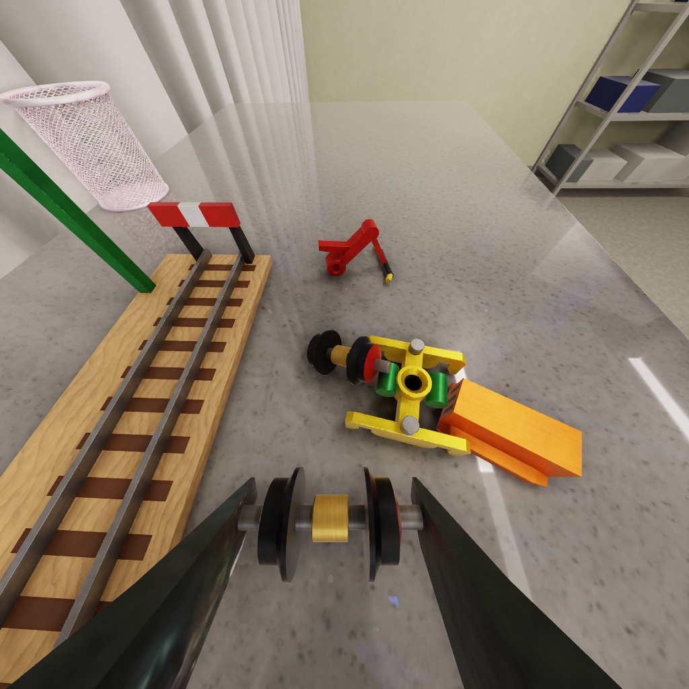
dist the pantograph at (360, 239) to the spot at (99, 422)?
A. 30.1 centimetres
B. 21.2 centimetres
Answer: B
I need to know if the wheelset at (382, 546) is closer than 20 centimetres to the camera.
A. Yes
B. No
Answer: A
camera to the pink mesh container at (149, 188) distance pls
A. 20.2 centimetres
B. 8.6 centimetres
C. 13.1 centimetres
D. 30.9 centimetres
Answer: D
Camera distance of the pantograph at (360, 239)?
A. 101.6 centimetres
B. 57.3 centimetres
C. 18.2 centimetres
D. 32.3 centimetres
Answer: C
